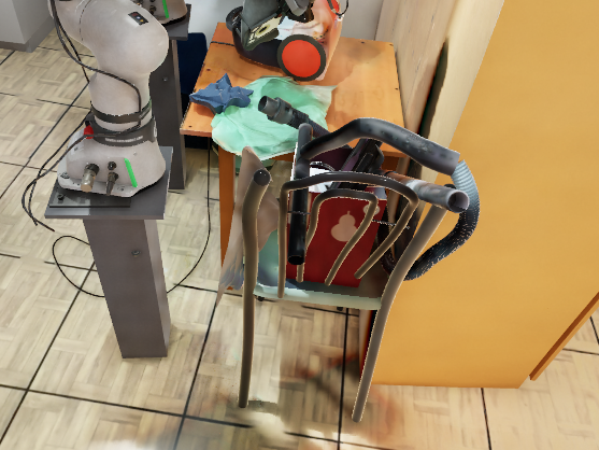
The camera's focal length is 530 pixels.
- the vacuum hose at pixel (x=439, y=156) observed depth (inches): 34.2
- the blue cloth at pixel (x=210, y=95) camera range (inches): 53.3
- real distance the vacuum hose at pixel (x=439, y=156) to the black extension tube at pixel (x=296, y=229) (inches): 11.5
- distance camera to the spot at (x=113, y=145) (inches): 42.2
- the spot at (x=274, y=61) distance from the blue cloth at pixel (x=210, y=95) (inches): 11.1
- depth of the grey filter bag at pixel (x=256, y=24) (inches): 47.9
